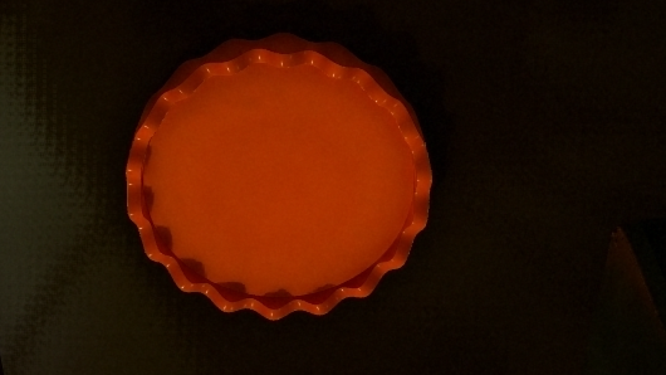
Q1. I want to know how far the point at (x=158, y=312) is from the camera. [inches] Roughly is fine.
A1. 5 inches

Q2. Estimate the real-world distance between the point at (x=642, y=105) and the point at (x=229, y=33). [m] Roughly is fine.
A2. 0.04 metres

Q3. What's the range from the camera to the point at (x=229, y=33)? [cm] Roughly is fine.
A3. 11 centimetres

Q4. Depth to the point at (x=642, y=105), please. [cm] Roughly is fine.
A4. 11 centimetres

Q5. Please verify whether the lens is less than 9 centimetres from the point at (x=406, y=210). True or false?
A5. False

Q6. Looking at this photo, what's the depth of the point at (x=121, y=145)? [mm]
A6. 113 millimetres

